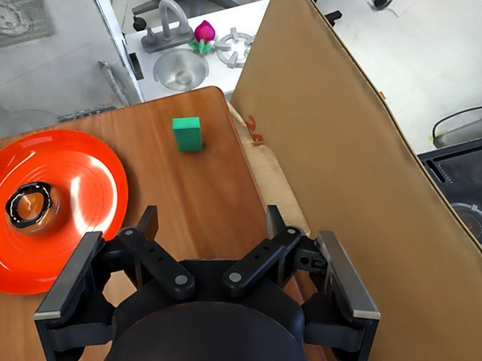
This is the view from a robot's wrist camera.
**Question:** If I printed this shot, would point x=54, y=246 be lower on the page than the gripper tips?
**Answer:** yep

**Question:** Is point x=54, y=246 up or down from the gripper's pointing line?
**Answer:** down

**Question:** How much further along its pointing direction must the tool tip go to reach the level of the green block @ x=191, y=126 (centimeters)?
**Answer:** 8.1 centimeters

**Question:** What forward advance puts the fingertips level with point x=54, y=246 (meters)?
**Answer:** 0.047 meters

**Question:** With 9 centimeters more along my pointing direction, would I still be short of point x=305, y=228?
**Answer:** nope

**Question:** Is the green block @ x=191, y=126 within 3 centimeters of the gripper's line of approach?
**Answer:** nope

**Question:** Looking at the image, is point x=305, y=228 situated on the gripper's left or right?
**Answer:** right

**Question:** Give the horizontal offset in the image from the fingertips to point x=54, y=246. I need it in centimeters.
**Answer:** left by 17.6 centimeters

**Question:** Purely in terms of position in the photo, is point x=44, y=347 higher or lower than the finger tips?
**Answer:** lower

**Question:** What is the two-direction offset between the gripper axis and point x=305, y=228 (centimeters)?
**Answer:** right by 9.8 centimeters, down by 4.7 centimeters

